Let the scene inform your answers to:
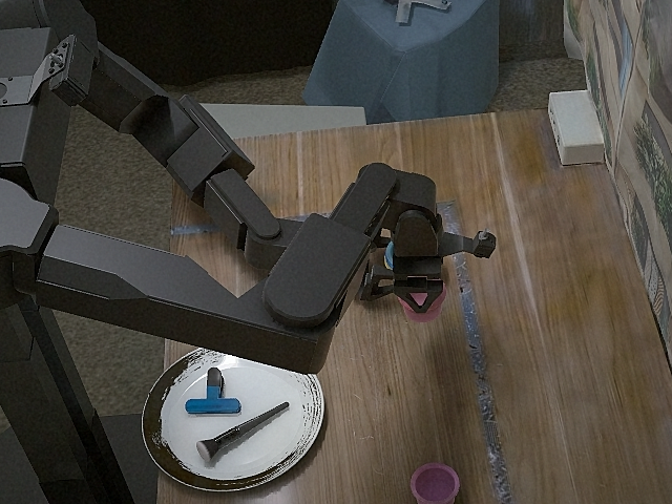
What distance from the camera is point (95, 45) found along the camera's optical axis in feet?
5.511

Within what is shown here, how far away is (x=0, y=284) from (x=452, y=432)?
670 mm

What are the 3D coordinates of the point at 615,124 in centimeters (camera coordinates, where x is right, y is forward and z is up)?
(41.8, 178.1, 19.1)

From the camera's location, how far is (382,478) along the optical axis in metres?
1.645

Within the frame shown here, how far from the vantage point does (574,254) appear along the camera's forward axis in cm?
188.5

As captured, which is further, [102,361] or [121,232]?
[121,232]

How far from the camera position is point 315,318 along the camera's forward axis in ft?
4.361

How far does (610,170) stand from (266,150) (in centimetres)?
59.8

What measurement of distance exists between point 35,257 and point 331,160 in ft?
2.736

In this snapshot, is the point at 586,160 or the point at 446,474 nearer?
the point at 446,474

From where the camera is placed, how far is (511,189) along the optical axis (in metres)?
1.994

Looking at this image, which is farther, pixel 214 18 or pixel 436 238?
pixel 214 18

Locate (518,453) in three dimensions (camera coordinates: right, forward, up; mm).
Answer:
(252, 1652, -278)

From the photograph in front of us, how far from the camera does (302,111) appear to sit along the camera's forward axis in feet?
9.974

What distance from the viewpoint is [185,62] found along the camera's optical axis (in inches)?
137.05

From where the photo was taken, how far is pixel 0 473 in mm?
2442

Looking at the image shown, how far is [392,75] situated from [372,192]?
1625 millimetres
